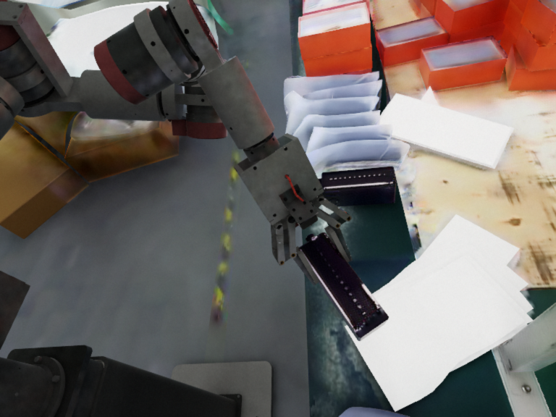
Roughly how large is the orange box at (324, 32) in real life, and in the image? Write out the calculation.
True size ≈ 18.0 cm
Edge pixels: (298, 38), (370, 24)
Apparent size = √((370 - 298)² + (38 - 24)²) = 73 px
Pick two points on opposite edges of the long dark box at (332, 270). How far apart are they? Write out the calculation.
True size ≈ 15.8 cm
Edge pixels: (308, 235), (374, 331)
Apparent size = √((374 - 308)² + (331 - 235)²) = 116 px
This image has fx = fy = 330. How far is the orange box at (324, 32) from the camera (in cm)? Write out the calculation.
Depth = focal length · true size / apparent size = 330 · 18.0 / 73 = 81.4 cm
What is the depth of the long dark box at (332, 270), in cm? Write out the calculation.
Depth = focal length · true size / apparent size = 330 · 15.8 / 116 = 44.9 cm
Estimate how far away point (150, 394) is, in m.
0.74
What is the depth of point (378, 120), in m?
0.79
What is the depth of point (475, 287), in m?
0.56
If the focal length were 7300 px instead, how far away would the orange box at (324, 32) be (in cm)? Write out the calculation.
Depth = focal length · true size / apparent size = 7300 · 18.0 / 73 = 1800.0 cm
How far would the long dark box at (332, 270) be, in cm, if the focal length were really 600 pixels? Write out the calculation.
Depth = focal length · true size / apparent size = 600 · 15.8 / 116 = 81.7 cm
